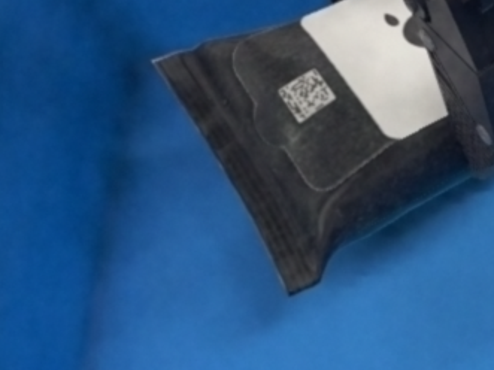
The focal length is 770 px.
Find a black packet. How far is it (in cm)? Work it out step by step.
Pixel: (306, 152)
Edges: (276, 25), (390, 223)
Size in the image = √((390 − 276)² + (223 − 25)²) = 228 px
Real size ≈ 6.5 cm
Depth = focal length × real size ÷ size in the image = 770 × 6.5 ÷ 228 = 22.0 cm
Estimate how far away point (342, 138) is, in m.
0.20
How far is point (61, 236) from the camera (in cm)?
23.4
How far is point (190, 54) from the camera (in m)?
0.23
